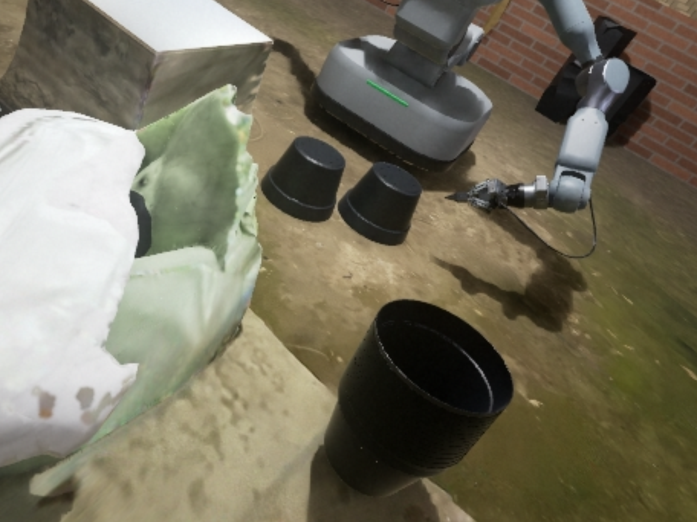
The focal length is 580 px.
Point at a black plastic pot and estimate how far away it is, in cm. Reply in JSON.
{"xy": [314, 171], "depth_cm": 150.2}
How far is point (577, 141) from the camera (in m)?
1.501
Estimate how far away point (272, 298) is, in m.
1.258
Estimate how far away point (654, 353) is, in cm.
169.8
